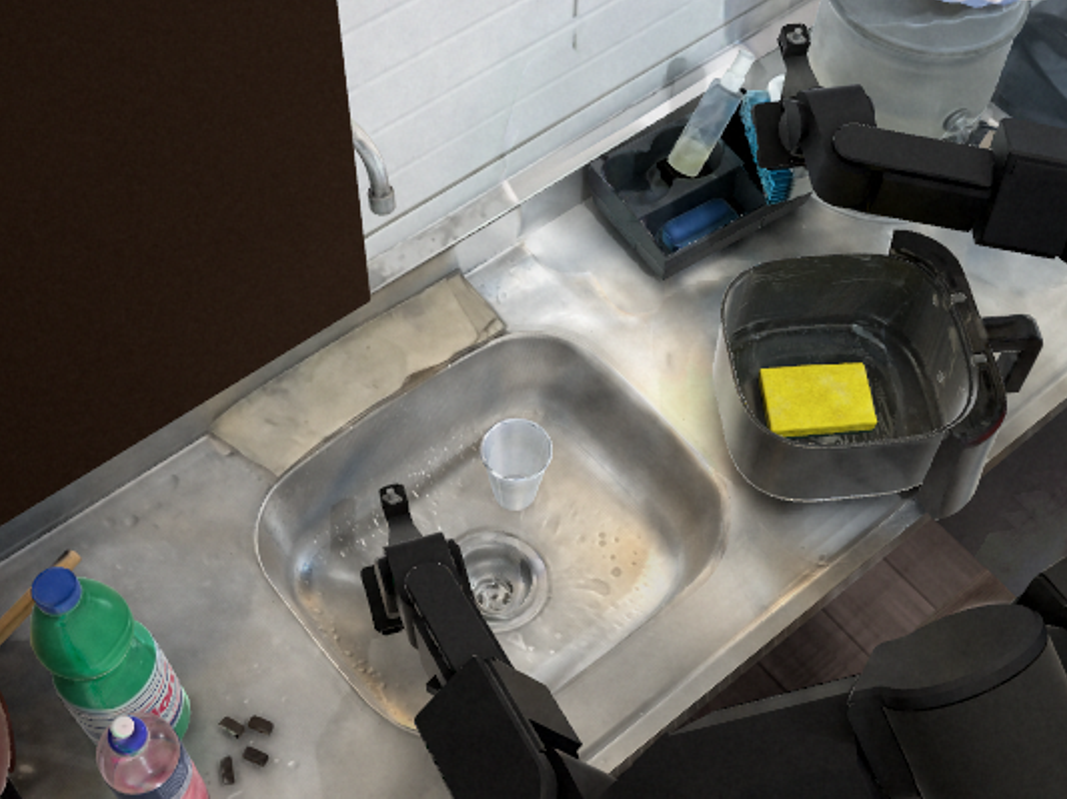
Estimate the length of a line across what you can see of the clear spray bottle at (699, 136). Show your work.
Actual size ≈ 10.9 cm
Edges: (680, 171), (727, 88)
Size in pixels = √((727 − 680)² + (171 − 88)²) = 95 px
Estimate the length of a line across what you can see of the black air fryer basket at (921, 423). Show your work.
Actual size ≈ 33.1 cm
Edges: (716, 347), (1020, 388)
Size in pixels = √((1020 − 716)² + (388 − 347)²) = 307 px
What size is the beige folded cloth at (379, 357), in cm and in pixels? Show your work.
Actual size ≈ 31.0 cm
Edges: (240, 450), (478, 293)
Size in pixels = √((478 − 240)² + (450 − 293)²) = 285 px
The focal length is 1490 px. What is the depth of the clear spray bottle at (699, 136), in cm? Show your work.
Distance from the camera = focal length × actual size ÷ size in pixels = 1490 × 10.9 ÷ 95 = 171.0 cm
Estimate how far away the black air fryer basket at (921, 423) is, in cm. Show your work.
Distance from the camera = focal length × actual size ÷ size in pixels = 1490 × 33.1 ÷ 307 = 160.6 cm
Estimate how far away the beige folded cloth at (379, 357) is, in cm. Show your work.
Distance from the camera = focal length × actual size ÷ size in pixels = 1490 × 31.0 ÷ 285 = 162.1 cm
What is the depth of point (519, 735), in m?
1.156
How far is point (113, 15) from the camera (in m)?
0.662
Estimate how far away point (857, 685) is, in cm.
100.0
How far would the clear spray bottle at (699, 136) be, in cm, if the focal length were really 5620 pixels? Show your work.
Distance from the camera = focal length × actual size ÷ size in pixels = 5620 × 10.9 ÷ 95 = 644.8 cm
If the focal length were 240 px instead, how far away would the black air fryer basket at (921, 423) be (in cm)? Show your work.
Distance from the camera = focal length × actual size ÷ size in pixels = 240 × 33.1 ÷ 307 = 25.9 cm
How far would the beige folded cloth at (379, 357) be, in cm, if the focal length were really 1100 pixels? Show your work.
Distance from the camera = focal length × actual size ÷ size in pixels = 1100 × 31.0 ÷ 285 = 119.6 cm
